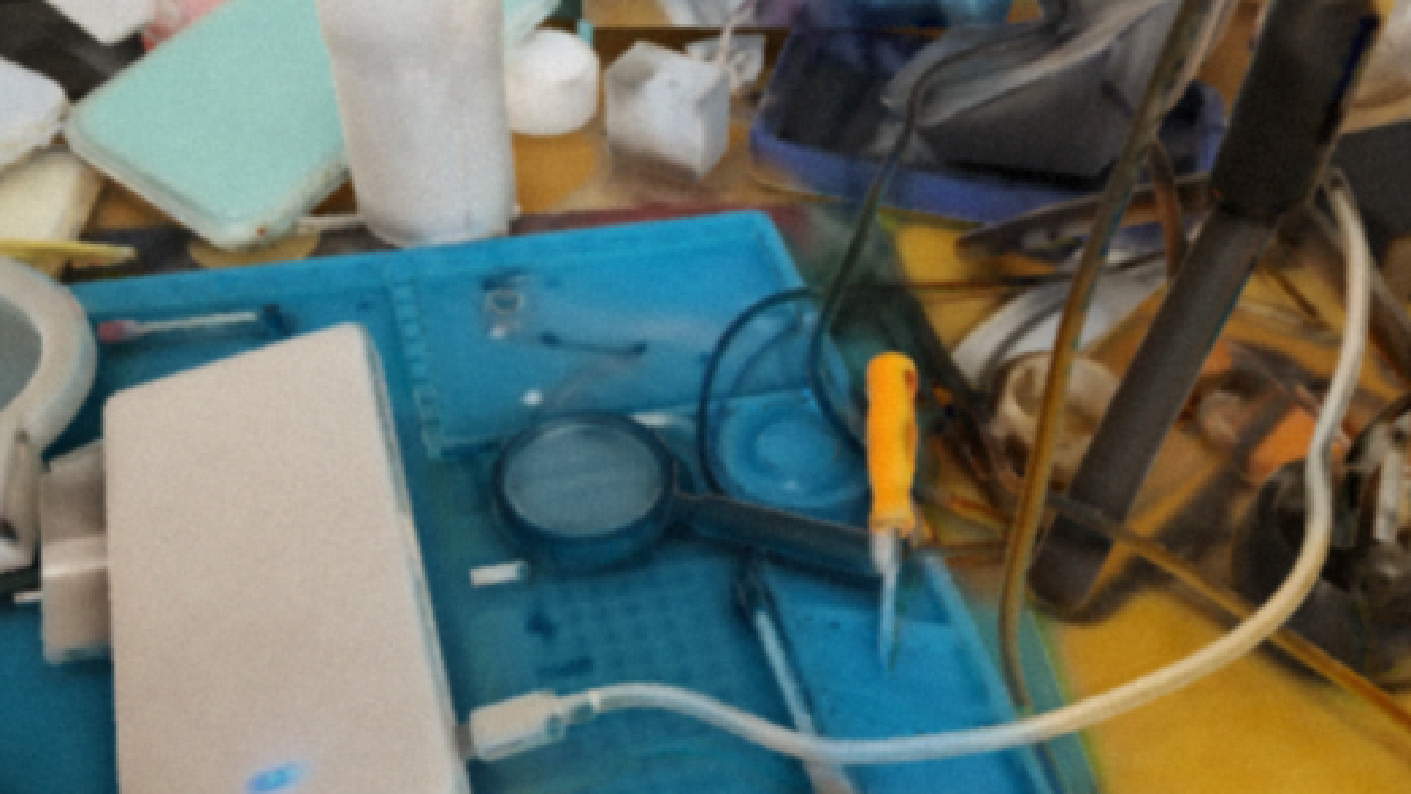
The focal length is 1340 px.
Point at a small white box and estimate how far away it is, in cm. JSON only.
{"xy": [662, 115], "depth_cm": 48.2}
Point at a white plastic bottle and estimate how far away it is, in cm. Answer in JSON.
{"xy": [450, 150], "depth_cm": 43.0}
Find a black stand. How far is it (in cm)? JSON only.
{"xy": [1325, 4], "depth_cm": 32.1}
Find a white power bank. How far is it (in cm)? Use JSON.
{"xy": [231, 624], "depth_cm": 32.3}
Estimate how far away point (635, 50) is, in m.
0.494
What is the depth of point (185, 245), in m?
0.461
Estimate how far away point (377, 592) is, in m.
0.322
